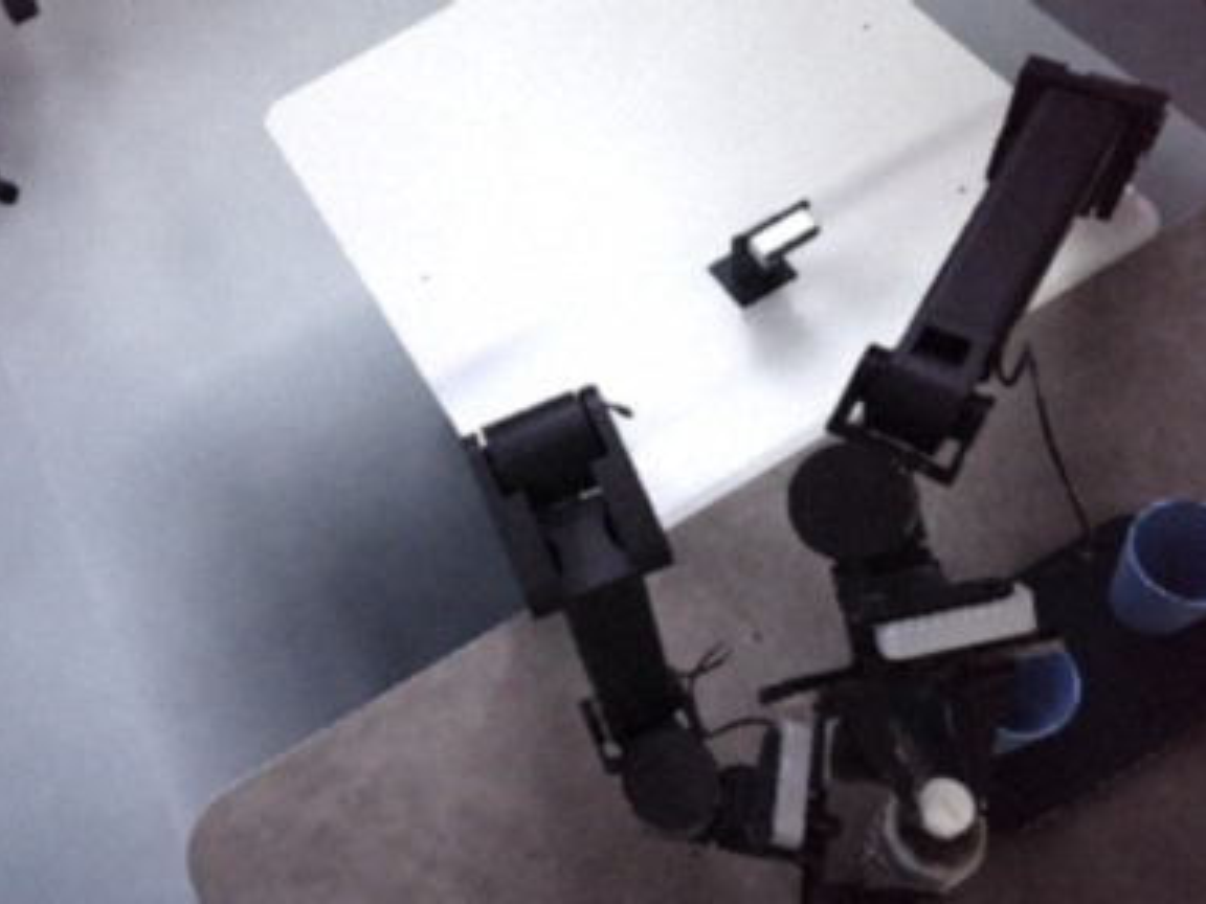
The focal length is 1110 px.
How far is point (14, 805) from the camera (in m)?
1.811
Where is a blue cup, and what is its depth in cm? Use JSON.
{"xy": [1166, 544], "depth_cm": 85.4}
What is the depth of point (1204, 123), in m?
1.957
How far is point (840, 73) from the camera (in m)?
1.187
